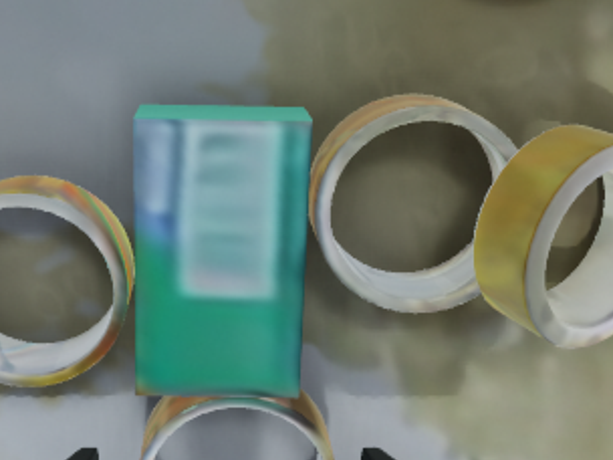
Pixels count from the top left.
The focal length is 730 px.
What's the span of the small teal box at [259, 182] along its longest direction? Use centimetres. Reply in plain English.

The estimated length of the small teal box at [259, 182] is 5.1 centimetres.

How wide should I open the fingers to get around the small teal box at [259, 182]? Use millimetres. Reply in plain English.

Side to side, the width of the small teal box at [259, 182] is about 29 millimetres.

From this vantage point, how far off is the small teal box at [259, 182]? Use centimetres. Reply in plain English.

The estimated depth of the small teal box at [259, 182] from the camera is 12.1 centimetres.

